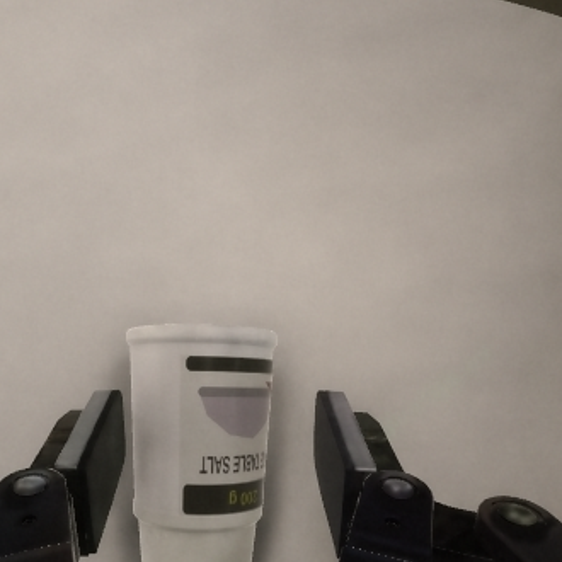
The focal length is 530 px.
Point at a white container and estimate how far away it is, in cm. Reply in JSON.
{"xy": [188, 445], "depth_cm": 13.6}
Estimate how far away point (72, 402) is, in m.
0.175
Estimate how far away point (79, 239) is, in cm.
18.5
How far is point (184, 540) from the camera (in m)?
0.137
